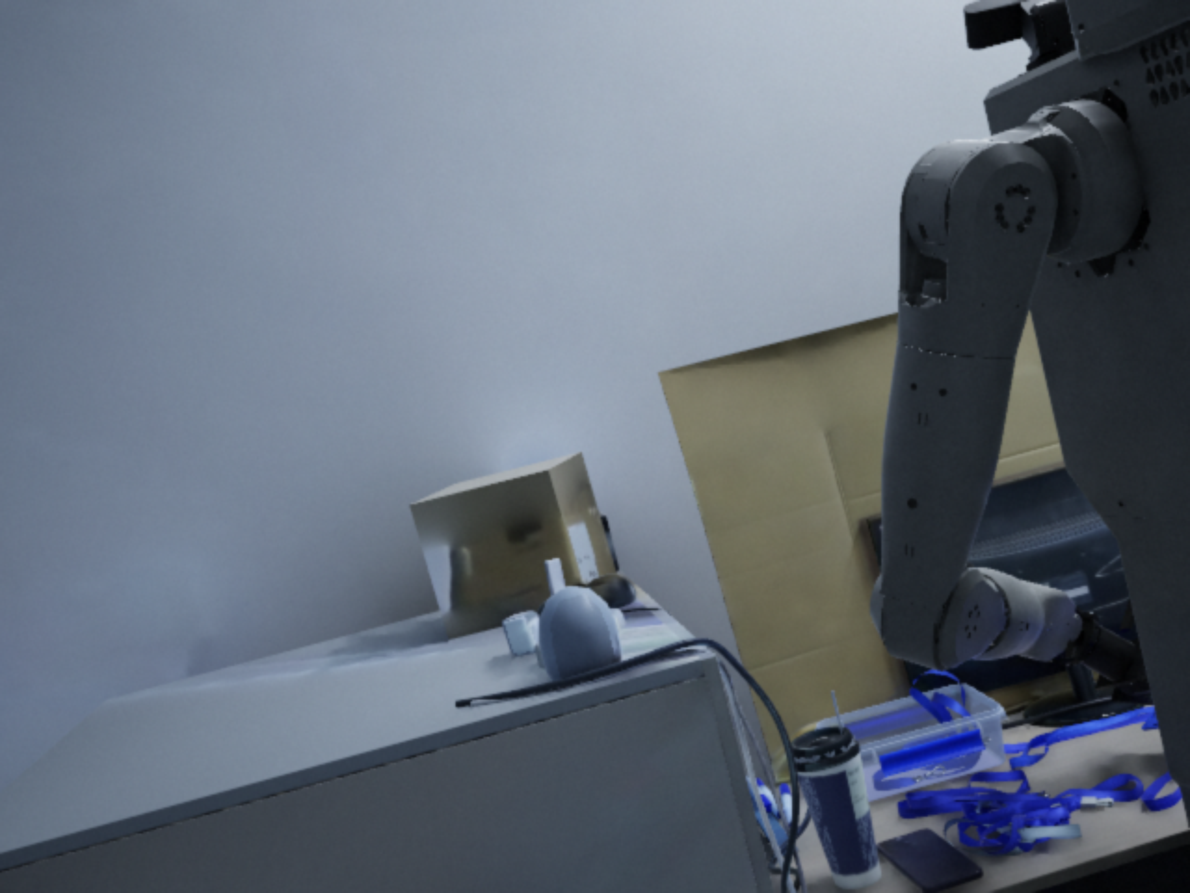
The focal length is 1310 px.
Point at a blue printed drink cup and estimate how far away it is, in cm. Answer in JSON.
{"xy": [848, 815], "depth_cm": 158.7}
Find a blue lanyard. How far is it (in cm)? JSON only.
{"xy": [1125, 795], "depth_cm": 165.6}
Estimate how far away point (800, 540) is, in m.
2.039
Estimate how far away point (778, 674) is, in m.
2.016
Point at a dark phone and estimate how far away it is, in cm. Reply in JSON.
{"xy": [945, 862], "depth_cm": 159.1}
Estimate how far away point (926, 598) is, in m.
1.311
